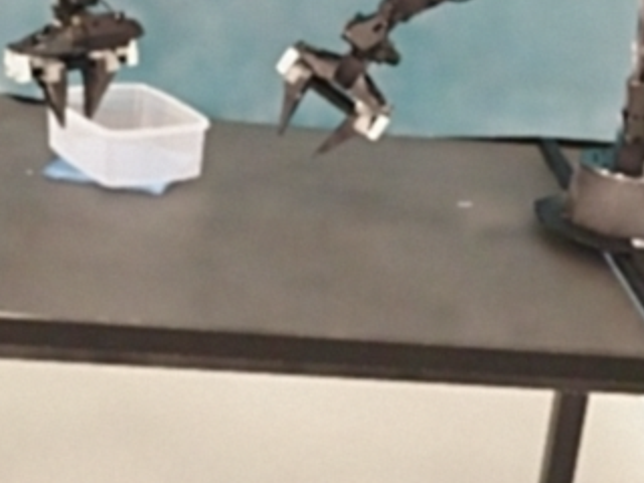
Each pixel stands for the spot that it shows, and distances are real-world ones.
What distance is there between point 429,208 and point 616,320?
353mm

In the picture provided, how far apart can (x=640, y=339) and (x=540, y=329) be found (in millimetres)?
106

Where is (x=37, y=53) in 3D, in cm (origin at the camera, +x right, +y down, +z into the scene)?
(-33.7, -22.4, 144.0)

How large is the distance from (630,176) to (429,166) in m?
0.368

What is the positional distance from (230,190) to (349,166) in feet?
0.689

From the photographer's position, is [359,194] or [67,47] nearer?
[67,47]

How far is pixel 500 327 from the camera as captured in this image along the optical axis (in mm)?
1240

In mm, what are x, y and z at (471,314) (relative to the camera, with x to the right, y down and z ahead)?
(158, 77, 1262)

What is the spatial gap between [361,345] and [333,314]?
0.059m

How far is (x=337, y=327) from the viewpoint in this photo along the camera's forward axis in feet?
3.964

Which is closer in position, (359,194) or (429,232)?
(429,232)

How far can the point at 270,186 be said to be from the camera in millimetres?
1579

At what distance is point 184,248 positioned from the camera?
1361 millimetres

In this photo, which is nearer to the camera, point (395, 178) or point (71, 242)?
point (71, 242)

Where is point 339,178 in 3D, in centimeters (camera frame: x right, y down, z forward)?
(2.4, -8.6, 163.4)

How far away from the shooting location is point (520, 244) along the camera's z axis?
57.61 inches

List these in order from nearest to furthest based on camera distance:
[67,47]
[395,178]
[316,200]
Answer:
1. [67,47]
2. [316,200]
3. [395,178]

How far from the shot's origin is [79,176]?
60.13 inches

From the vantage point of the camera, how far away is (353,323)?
4.002ft

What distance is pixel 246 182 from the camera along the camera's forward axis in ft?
5.201

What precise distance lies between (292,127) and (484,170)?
1.008 ft

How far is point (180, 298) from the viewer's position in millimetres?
1238

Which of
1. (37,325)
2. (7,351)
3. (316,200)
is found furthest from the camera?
(316,200)
